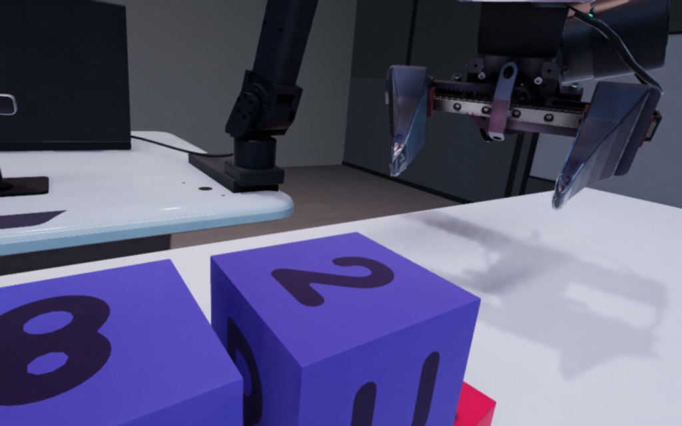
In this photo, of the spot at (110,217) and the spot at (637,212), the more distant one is the spot at (637,212).
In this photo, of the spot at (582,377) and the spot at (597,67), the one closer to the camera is the spot at (582,377).
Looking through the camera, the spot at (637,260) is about 406 millimetres away.
